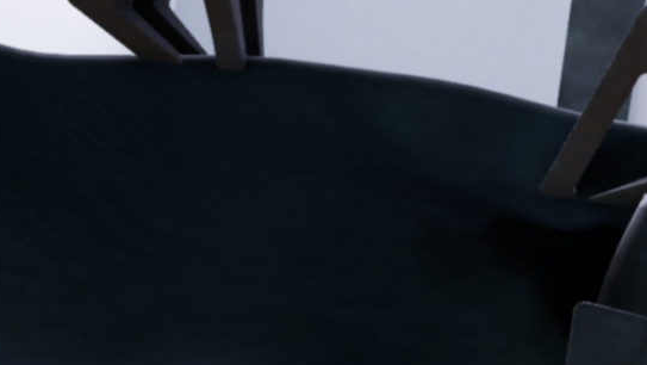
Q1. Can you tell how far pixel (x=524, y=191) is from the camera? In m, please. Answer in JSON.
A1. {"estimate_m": 0.449}

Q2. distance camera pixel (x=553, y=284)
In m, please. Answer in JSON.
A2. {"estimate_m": 0.419}

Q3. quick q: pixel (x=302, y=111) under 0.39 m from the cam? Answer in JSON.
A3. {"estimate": false}

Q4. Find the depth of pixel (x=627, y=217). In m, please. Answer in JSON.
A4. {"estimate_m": 0.434}

